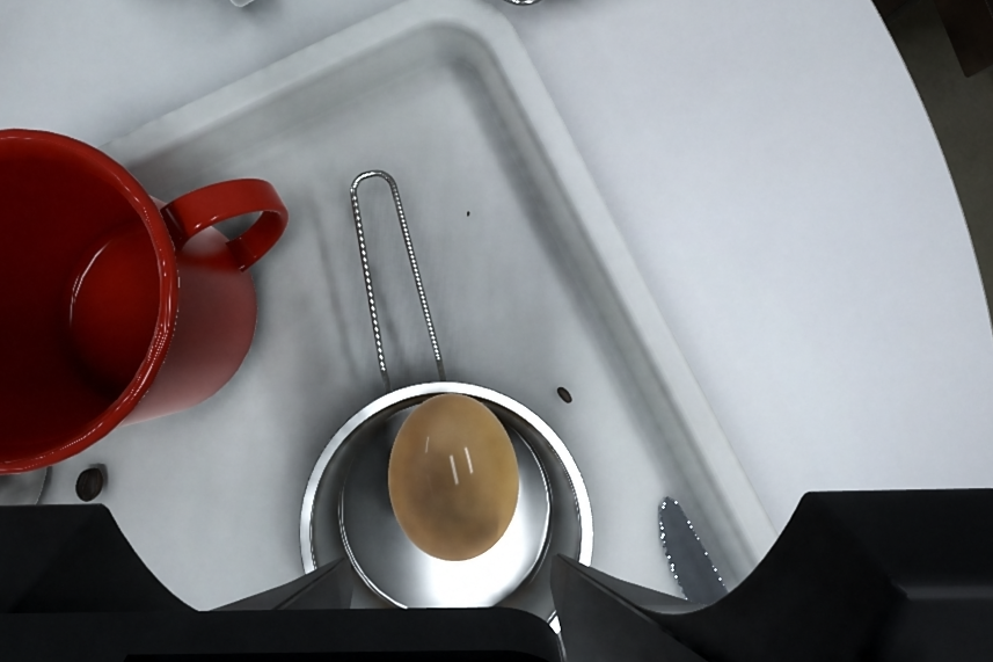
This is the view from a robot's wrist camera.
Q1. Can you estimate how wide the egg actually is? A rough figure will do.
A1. 4 cm

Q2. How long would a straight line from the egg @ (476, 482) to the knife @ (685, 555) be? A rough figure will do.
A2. 10 cm

